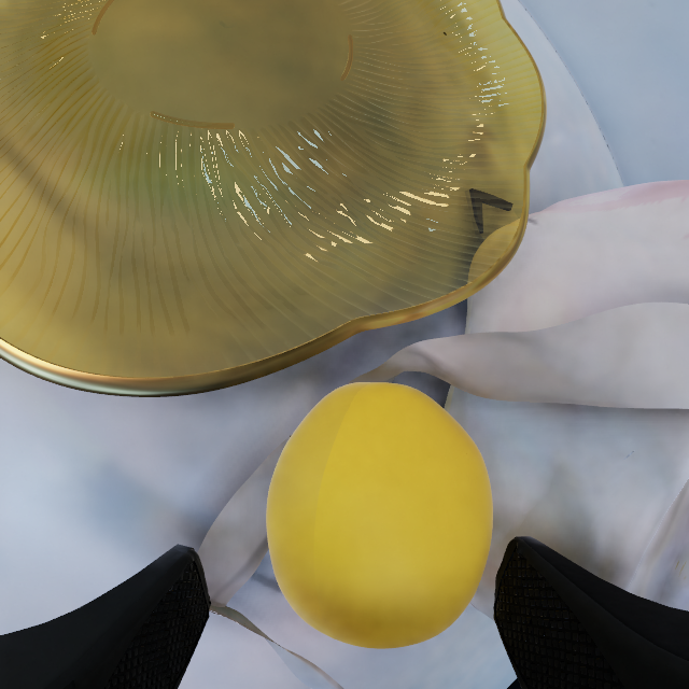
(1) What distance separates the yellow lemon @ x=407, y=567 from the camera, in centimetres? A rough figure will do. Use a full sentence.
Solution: Relative to the camera, the yellow lemon @ x=407, y=567 sits at a depth of 6 centimetres.
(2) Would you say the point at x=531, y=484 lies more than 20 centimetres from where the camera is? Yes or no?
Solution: no
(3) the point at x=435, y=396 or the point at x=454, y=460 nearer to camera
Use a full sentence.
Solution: In the depth comparison of the point at x=435, y=396 and the point at x=454, y=460, the closer one is the point at x=454, y=460.
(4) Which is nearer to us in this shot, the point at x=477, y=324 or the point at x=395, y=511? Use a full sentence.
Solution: When the point at x=477, y=324 and the point at x=395, y=511 are compared by distance to the camera, the closer is the point at x=395, y=511.
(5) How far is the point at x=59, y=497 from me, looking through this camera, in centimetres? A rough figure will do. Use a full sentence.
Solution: The distance between the lens and the point at x=59, y=497 is 8 centimetres.
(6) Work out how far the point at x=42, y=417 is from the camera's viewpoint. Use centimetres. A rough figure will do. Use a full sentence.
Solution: Seen from the camera, the point at x=42, y=417 lies at a depth of 7 centimetres.
